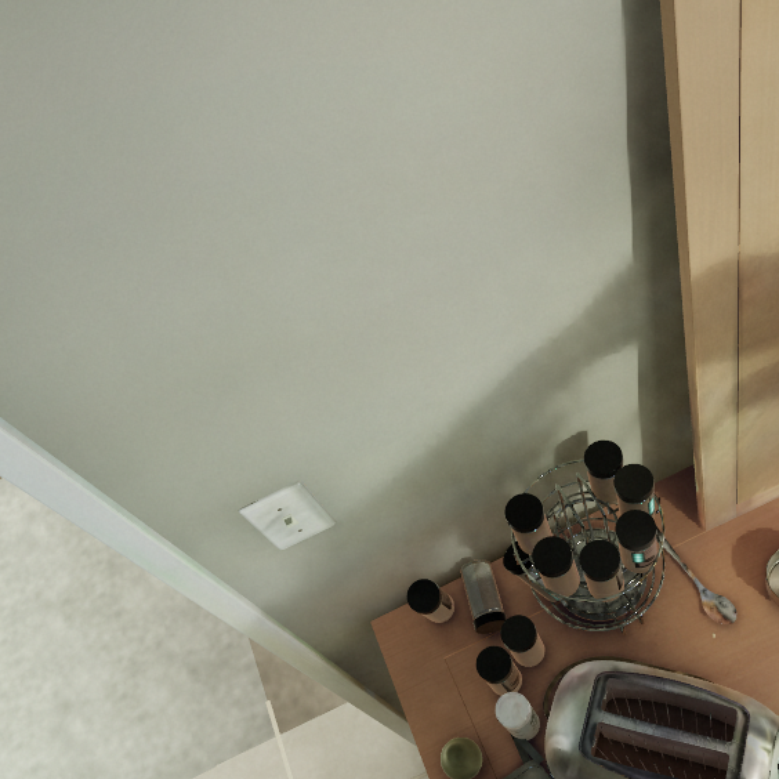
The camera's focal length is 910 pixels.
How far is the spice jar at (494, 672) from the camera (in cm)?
109.2
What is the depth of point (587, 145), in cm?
70.5
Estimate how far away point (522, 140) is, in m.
0.674
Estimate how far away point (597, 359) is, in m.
0.967
